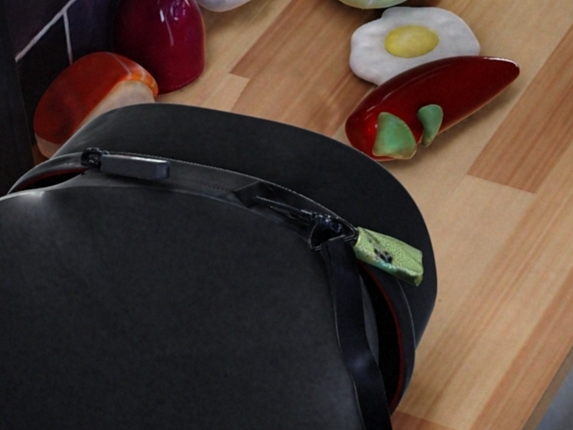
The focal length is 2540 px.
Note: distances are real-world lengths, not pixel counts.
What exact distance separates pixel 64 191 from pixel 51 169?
20 millimetres

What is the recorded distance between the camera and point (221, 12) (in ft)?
3.599

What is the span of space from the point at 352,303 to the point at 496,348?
136 millimetres

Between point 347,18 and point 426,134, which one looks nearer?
point 426,134

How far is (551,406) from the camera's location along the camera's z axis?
3.214ft

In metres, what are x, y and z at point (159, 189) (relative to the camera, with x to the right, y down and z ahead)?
(-0.041, -0.008, 0.824)

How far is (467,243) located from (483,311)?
0.127ft

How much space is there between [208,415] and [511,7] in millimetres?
320

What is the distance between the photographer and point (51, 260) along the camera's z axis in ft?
2.762

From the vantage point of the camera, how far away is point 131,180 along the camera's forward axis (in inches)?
32.67

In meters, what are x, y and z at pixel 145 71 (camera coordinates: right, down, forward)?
(-0.057, -0.058, 1.026)

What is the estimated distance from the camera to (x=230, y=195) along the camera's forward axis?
32.30 inches

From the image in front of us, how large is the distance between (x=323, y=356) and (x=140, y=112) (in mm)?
117

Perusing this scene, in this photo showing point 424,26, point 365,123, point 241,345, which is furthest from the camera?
point 424,26

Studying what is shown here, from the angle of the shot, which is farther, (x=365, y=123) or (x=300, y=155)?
(x=365, y=123)

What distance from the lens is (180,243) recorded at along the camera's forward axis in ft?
2.709

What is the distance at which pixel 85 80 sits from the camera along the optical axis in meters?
1.009

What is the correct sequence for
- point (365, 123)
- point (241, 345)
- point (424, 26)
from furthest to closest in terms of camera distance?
point (424, 26), point (365, 123), point (241, 345)

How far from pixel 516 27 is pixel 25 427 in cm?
32.3

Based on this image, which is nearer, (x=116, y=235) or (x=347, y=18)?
(x=116, y=235)

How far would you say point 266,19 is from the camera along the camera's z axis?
109.1cm

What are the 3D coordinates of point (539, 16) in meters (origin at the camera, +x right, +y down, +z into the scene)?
(0.108, -0.085, 1.085)

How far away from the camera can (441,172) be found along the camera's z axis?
1.007 meters
